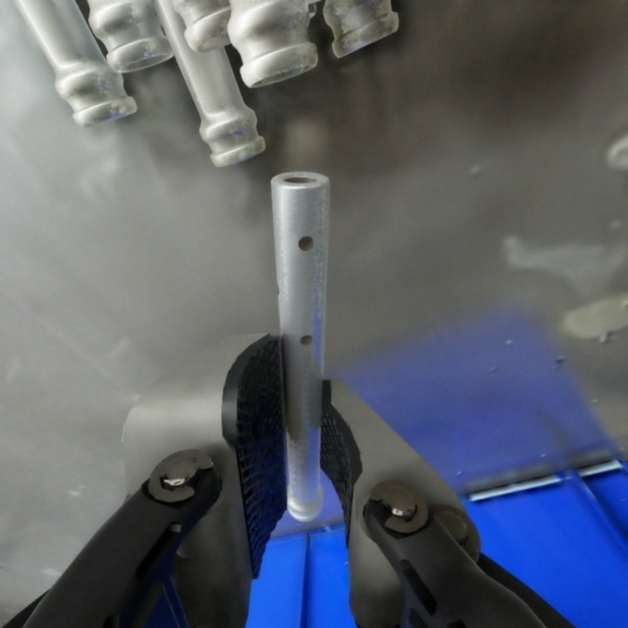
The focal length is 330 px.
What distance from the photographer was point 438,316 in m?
0.130

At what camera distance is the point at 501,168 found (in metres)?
0.098

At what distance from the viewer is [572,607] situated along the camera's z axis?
6.25 inches

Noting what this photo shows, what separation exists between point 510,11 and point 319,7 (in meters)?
0.045

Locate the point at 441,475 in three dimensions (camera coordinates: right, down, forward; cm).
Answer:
(7.8, 9.9, 20.2)

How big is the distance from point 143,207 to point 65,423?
0.134 metres

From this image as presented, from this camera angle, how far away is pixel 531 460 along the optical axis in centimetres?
19.3

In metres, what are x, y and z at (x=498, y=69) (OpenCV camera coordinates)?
(0.047, -0.062, 0.084)

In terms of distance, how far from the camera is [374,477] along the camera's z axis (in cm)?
6.5

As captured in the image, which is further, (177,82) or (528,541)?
(528,541)

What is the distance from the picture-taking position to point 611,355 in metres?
0.143

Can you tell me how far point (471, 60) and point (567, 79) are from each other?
0.086 feet

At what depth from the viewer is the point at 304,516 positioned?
0.424 ft

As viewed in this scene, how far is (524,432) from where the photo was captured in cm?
17.6

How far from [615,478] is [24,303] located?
0.986 ft

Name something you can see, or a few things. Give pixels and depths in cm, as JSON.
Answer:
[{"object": "silver rod", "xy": [303, 275], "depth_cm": 6.8}]

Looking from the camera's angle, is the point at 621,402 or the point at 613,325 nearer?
the point at 613,325

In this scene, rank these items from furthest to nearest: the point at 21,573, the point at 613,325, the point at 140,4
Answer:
the point at 21,573, the point at 613,325, the point at 140,4
